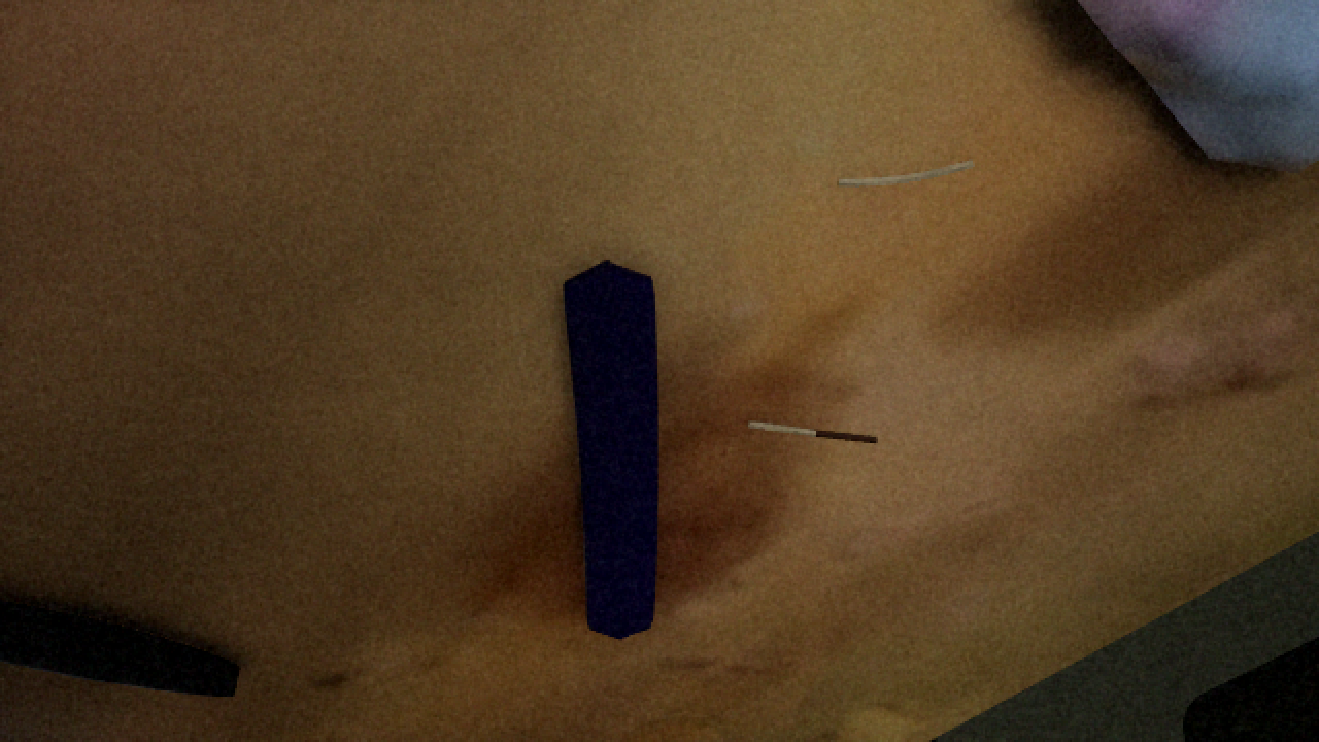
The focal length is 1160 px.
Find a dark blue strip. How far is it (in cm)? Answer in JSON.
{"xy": [631, 431], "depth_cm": 15.3}
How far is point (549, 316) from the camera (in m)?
0.14
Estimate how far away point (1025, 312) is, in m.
0.15
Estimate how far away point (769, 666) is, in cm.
20.4
